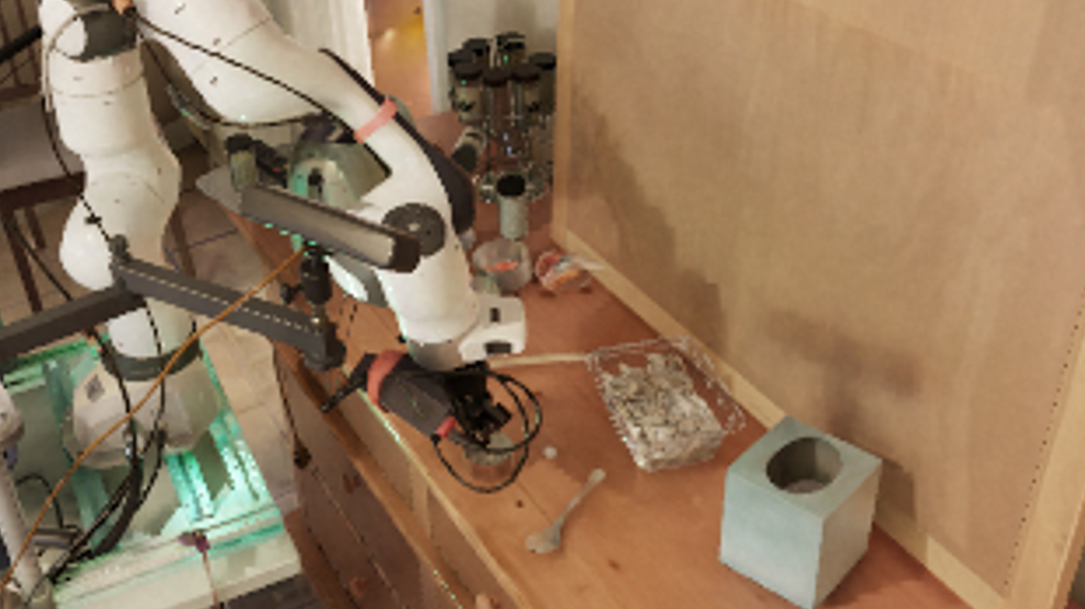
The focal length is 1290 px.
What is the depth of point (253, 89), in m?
1.33
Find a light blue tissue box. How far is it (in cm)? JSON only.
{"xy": [803, 505], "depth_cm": 126.8}
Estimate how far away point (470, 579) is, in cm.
170.3
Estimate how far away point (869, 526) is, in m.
1.36
